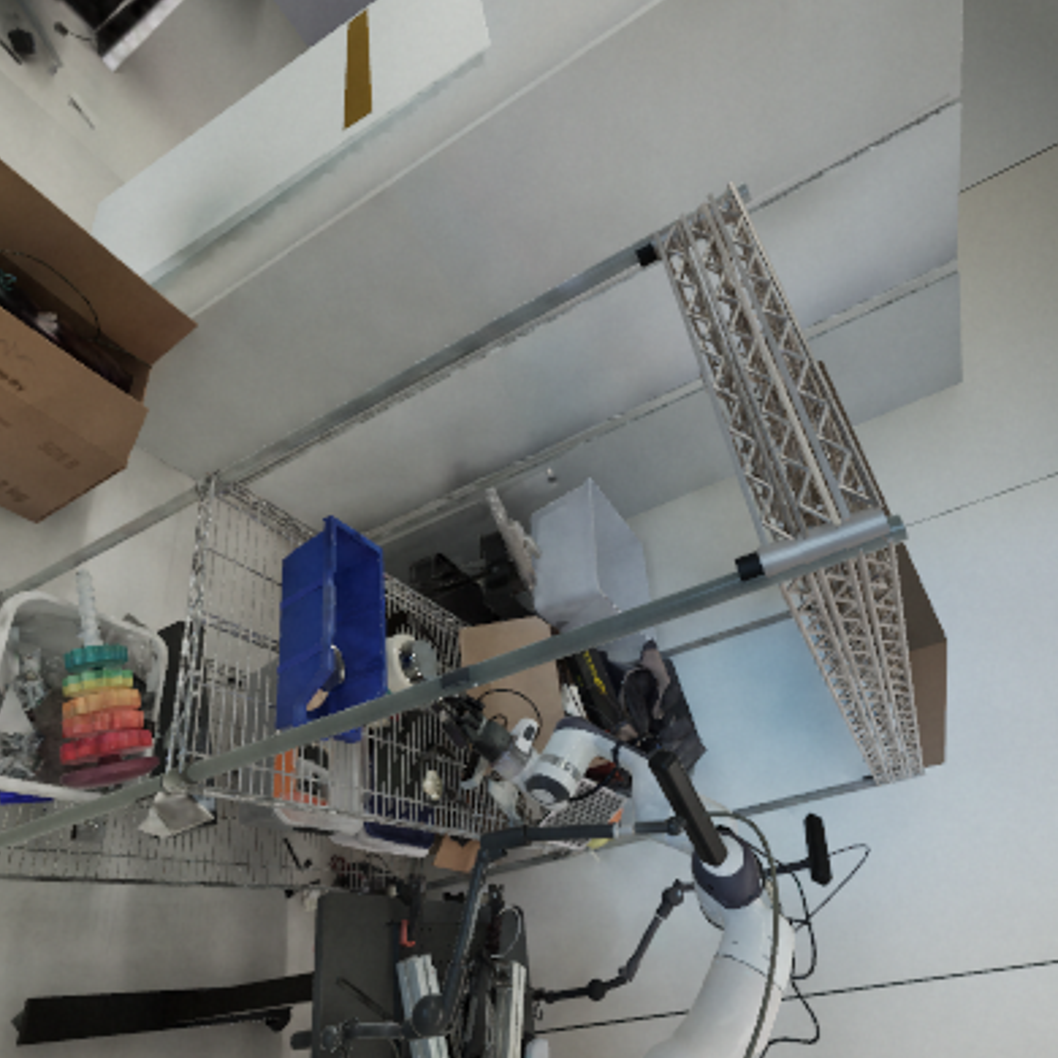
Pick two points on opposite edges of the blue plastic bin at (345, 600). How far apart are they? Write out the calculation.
Physical span ~ 17.3 cm
Opposite edges: (279, 622), (384, 627)
Apparent span = sqrt((384 - 279)**2 + (627 - 622)**2) = 105 px
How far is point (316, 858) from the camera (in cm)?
202.4
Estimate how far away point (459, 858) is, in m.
2.13
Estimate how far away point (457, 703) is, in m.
1.47
